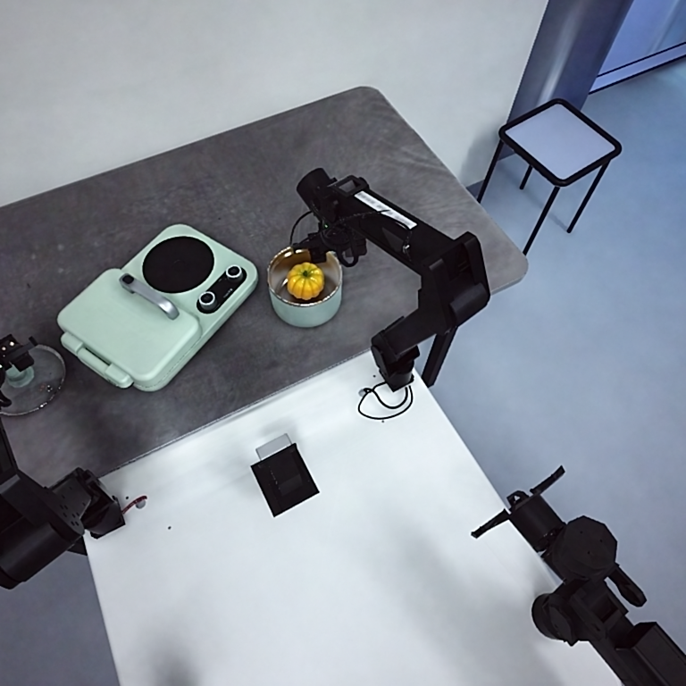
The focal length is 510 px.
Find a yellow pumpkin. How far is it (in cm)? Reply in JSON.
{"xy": [308, 280], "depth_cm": 109.7}
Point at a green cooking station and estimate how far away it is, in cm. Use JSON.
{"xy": [112, 337], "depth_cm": 99.0}
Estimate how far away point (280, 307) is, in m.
1.070
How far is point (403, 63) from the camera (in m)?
1.524
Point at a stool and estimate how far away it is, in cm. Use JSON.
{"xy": [554, 148], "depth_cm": 182.1}
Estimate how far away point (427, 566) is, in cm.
86.7
